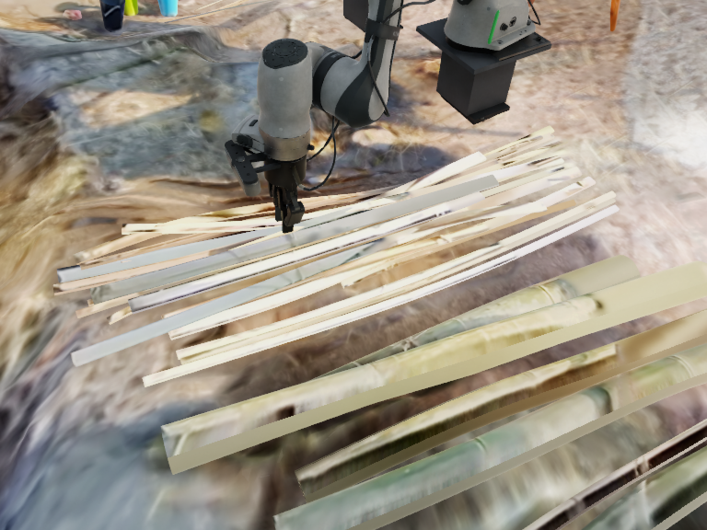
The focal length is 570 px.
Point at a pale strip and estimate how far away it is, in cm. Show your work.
Position in the image: (140, 260)
Endpoints: (58, 275), (275, 233)
Size in pixels = √((275 - 58)² + (275 - 233)²) = 221 px
Actual size ≈ 39.0 cm
Depth = focal length × actual size / size in pixels = 570 × 39.0 / 221 = 100.6 cm
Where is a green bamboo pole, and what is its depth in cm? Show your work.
Position in the image: (504, 455)
Endpoints: (489, 431), (505, 471)
Size in pixels = √((505 - 489)² + (471 - 431)²) = 43 px
Actual size ≈ 6.2 cm
Depth = focal length × actual size / size in pixels = 570 × 6.2 / 43 = 82.2 cm
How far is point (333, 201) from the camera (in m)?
1.208
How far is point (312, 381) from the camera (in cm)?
87.1
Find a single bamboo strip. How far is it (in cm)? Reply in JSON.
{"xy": [202, 266], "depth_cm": 103.5}
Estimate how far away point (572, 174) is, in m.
1.323
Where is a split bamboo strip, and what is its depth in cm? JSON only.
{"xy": [227, 278], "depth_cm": 102.7}
